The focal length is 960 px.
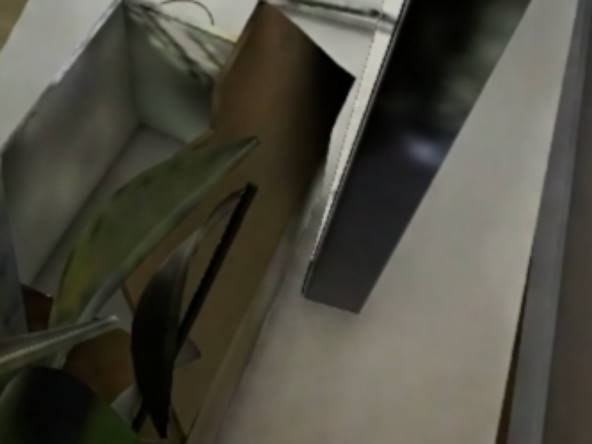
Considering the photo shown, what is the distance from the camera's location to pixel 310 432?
0.58 meters

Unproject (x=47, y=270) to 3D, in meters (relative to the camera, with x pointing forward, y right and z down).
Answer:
(0.614, -0.156, 0.031)

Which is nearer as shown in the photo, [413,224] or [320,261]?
[320,261]

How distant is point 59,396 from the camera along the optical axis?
0.560 feet

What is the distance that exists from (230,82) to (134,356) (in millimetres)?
180

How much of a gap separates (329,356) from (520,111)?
233 mm

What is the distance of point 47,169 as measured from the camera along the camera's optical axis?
1.861ft

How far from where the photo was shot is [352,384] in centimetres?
59.3

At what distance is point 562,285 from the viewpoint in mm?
1148

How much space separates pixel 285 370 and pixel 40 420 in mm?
430

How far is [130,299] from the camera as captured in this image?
348 mm

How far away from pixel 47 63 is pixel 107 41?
144mm

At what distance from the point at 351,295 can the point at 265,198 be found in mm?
126

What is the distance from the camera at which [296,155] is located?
0.47 meters

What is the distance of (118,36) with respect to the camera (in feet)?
1.88

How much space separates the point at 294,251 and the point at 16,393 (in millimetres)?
441

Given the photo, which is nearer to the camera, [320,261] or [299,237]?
[320,261]

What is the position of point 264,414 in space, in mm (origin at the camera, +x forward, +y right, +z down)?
(583, -19, 116)

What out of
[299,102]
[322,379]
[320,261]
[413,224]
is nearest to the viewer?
[299,102]

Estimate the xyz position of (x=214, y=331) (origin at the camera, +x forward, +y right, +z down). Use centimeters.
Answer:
(43.6, -3.7, 4.9)

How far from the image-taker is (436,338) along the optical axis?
60.7 cm

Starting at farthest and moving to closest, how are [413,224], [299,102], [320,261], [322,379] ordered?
[413,224] → [322,379] → [320,261] → [299,102]
